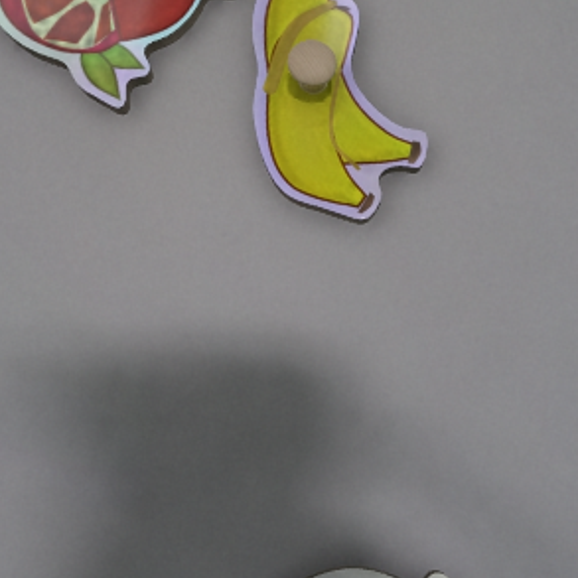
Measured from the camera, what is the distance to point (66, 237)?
0.17m

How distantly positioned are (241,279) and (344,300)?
0.03 meters

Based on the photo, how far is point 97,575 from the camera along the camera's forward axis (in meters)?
0.14

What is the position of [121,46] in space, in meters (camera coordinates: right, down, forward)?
(-0.043, -0.065, 0.175)

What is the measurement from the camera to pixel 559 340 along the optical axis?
14.8cm

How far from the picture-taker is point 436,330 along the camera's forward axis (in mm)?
151

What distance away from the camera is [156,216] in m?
0.17

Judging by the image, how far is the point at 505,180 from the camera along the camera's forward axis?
161 millimetres

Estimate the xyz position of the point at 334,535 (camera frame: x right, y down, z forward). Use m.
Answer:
(0.012, 0.064, 0.139)

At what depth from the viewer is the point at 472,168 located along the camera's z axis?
6.41 inches

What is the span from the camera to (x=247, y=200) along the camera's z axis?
165 millimetres

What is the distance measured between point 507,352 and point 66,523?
0.12 metres

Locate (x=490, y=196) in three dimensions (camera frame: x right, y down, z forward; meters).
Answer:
(0.059, -0.026, 0.160)

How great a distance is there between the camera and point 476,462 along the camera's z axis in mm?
141
